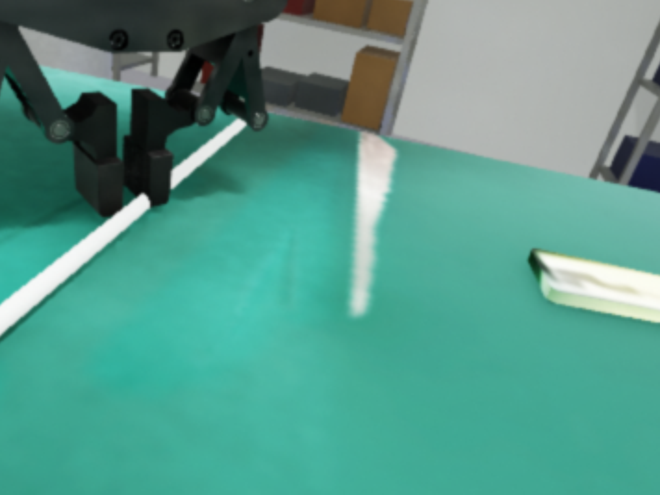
### What's the camera depth reading for the spot at 97,41?
Options: 12.4 cm | 25.6 cm | 52.8 cm | 108.8 cm
12.4 cm

### What's the camera depth reading for the spot at 2,306?
Options: 22.9 cm | 10.7 cm
10.7 cm

### What's the camera depth reading for the spot at 557,256?
Options: 18.7 cm | 11.0 cm
18.7 cm

### What's the camera depth reading for the spot at 56,56?
Options: 87.0 cm | 20.2 cm | 41.9 cm | 180.8 cm
41.9 cm

### What's the camera depth reading for the spot at 58,65?
Options: 89.3 cm | 20.1 cm | 42.3 cm | 188.5 cm
42.3 cm

### What's the camera depth reading for the spot at 99,21?
Options: 24.5 cm | 3.0 cm | 6.1 cm | 12.2 cm
12.2 cm

### So how far away from us is the spot at 54,117 in this picture?
Options: 6.2 cm | 12.9 cm
12.9 cm

### Can you estimate how far the spot at 97,41 is from the spot at 56,56?
Options: 35.5 cm | 150.8 cm | 73.1 cm
35.5 cm

